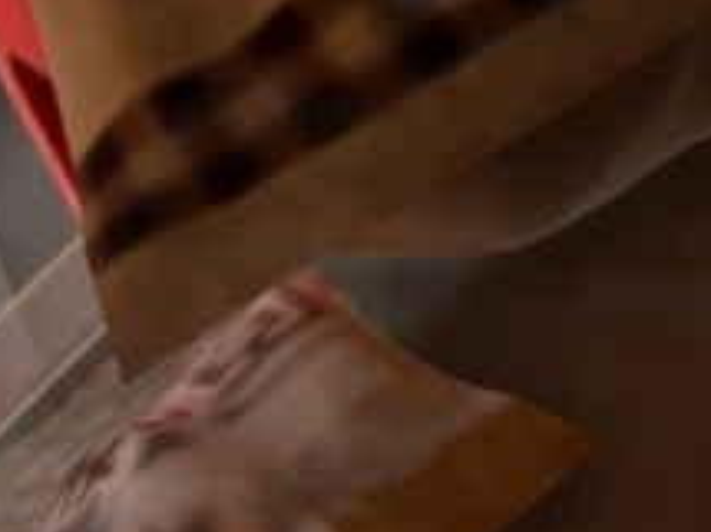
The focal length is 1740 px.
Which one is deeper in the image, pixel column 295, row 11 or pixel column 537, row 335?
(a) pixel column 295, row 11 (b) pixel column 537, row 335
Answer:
b
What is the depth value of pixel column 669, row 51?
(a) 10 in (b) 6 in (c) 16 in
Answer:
b
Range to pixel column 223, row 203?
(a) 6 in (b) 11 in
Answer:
a
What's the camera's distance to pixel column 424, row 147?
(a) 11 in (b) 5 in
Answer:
b
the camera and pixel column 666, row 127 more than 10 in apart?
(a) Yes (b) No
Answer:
b
